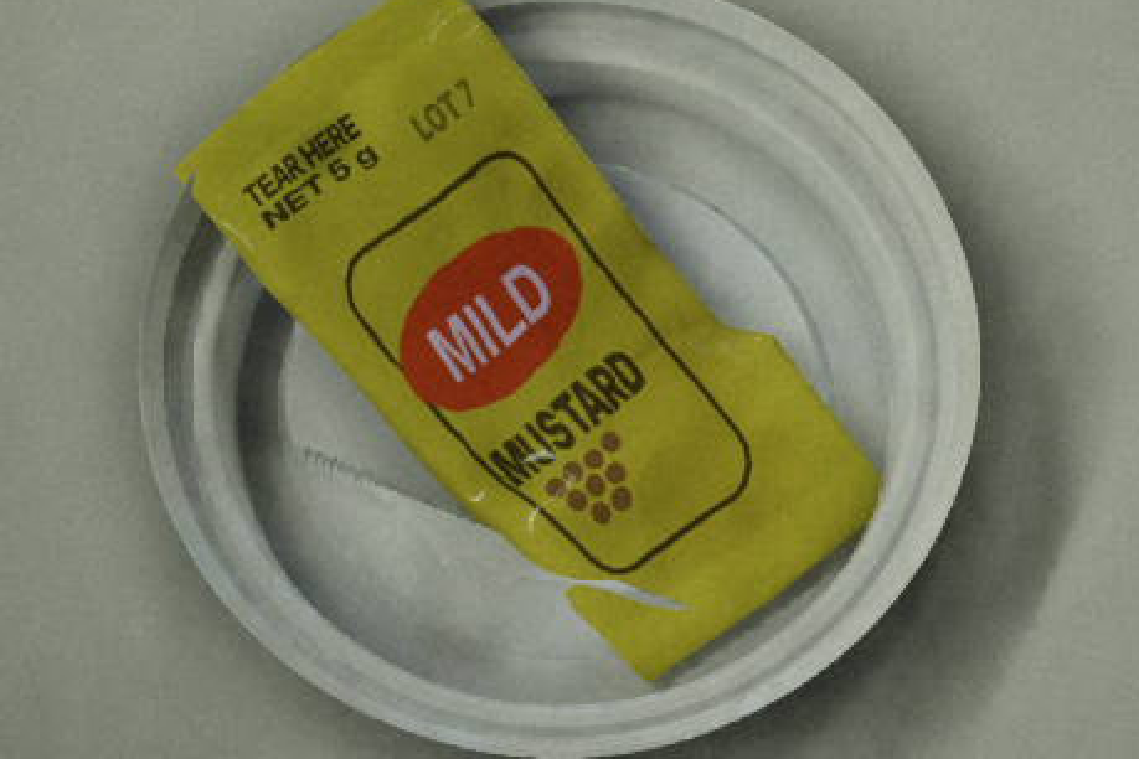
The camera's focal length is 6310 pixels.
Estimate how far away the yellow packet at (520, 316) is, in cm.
70.3
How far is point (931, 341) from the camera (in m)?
0.70
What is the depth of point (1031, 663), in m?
0.70
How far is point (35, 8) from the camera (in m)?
0.73
